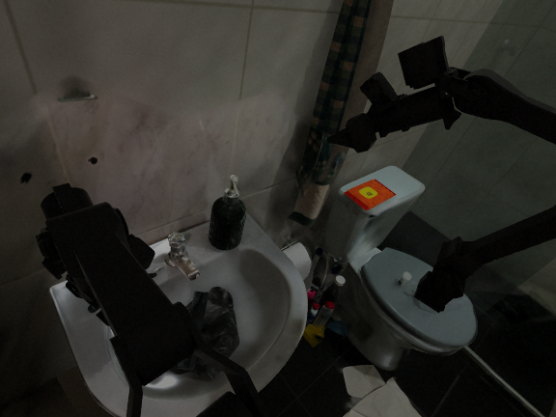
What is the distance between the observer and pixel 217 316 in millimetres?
658

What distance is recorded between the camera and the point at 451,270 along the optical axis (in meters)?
0.625

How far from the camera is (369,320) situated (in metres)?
1.332

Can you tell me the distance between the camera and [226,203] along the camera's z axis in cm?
62.0

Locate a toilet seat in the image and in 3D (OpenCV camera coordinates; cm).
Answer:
[388, 315], at (40.7, 39.4, 113.7)

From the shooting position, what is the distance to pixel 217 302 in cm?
70.0

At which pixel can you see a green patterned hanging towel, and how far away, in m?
(349, 50), 0.595 m

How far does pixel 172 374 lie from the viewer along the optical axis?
589 mm

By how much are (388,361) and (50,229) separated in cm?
143.7

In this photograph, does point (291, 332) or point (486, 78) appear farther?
point (291, 332)

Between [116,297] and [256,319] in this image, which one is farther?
[256,319]

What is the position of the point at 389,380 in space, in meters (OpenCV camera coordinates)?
(0.479, 0.742, 1.326)

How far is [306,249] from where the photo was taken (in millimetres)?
1104

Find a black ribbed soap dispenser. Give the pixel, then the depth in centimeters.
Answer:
[224,234], 64.7 centimeters

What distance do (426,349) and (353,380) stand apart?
35.7 cm

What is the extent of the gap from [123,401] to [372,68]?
2.528ft

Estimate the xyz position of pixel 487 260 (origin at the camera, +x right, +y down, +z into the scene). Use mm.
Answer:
(402, 99, 596)

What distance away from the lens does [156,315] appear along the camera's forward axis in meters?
0.203

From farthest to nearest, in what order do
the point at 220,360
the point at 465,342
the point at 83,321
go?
1. the point at 465,342
2. the point at 83,321
3. the point at 220,360

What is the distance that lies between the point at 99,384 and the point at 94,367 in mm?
29
